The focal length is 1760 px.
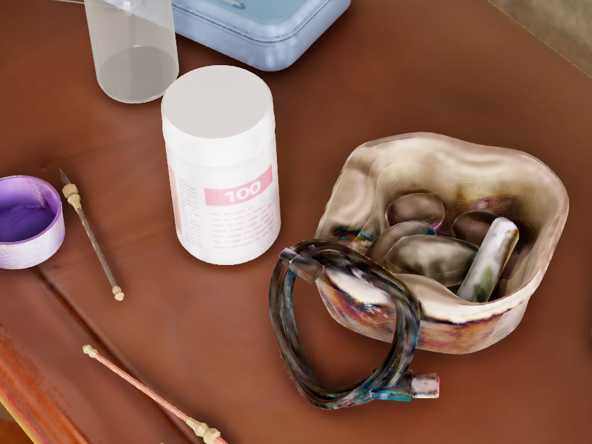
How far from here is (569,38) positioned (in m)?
1.029

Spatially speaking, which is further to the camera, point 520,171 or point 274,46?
point 274,46

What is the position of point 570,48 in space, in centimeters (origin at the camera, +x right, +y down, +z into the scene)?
(16.1, -10.2, 103.4)

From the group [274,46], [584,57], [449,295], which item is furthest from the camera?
[584,57]

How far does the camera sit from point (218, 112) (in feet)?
2.710

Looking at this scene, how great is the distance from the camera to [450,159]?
2.831 ft

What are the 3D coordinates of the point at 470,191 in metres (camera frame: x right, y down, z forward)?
(0.086, -0.015, 0.864)

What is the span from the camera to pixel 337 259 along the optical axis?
0.814 meters

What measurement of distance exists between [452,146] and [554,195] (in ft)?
0.189

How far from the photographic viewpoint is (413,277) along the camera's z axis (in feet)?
2.661

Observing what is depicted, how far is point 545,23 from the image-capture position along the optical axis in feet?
3.413

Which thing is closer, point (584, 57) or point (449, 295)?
point (449, 295)

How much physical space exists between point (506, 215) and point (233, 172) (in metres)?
0.142

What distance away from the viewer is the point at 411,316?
792mm

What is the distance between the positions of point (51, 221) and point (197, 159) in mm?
117

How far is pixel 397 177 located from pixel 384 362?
117 millimetres

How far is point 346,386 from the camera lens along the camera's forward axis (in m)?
0.812

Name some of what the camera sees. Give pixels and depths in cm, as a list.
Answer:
- black coiled cable [297,367]: 82.1 cm
- white tube [479,288]: 82.3 cm
- purple bottle cap [23,228]: 90.1 cm
